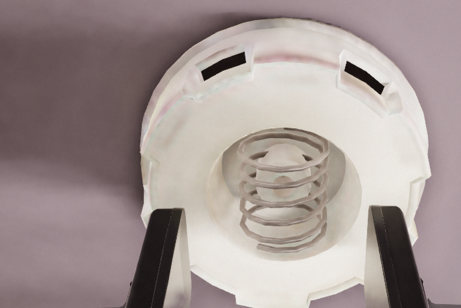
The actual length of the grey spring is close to 3 cm.
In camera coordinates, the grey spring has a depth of 15 cm.
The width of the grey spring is 2 cm.
